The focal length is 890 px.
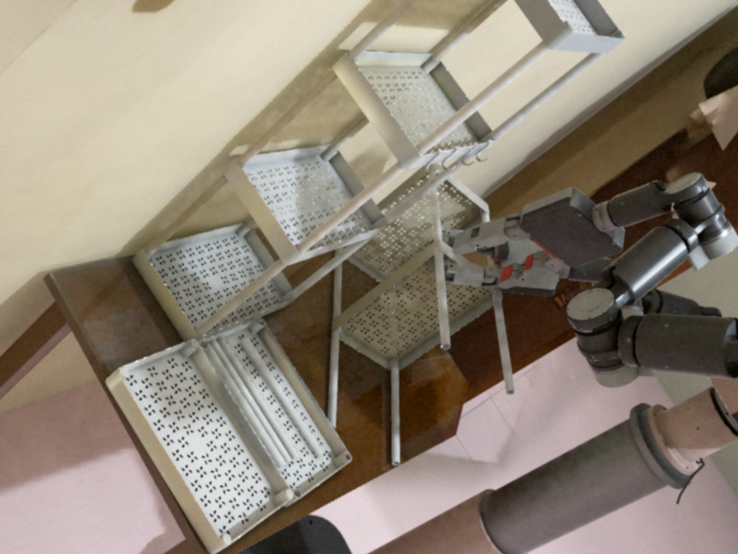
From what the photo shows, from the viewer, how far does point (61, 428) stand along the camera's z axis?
2200 millimetres

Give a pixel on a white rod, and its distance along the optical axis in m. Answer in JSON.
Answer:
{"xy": [319, 453], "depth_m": 1.645}

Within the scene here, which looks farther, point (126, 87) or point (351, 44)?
point (351, 44)

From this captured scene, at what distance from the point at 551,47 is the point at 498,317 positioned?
2.348ft

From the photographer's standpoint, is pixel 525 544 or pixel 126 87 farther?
pixel 525 544

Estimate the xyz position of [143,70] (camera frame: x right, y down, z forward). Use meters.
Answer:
(-0.269, -0.248, 1.072)

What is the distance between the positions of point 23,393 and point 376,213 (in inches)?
38.46

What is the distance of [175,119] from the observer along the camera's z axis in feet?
4.074

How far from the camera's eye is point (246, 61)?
120.8 cm

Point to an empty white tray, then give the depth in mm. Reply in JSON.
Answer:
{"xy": [255, 457], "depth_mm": 1533}

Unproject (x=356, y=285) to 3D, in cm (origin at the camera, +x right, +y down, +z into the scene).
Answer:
(-2.9, 2.1, 208.9)

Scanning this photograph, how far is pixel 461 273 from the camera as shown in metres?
1.745

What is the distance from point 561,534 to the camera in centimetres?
171.0

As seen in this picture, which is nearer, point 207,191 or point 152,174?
point 152,174

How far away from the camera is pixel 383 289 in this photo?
1830 mm

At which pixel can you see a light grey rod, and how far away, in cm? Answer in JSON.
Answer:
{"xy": [496, 304], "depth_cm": 181.2}

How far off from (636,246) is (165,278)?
2.714 feet

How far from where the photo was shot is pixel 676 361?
1.203m

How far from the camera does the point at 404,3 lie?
49.63 inches

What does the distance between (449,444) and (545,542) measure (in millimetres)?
1669
